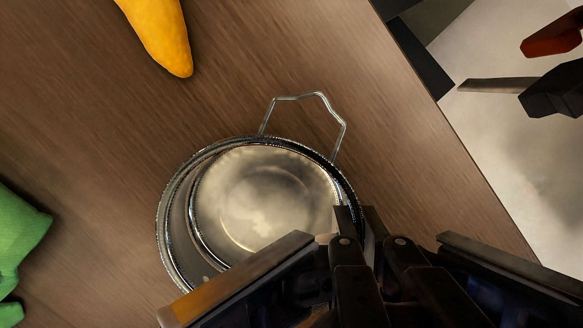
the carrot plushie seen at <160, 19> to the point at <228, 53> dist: 3.9 centimetres
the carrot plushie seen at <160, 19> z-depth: 15.7 centimetres
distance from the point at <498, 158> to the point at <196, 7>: 101.0 centimetres
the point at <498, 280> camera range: 10.3 centimetres
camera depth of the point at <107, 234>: 21.4 centimetres
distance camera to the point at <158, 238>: 15.2 centimetres
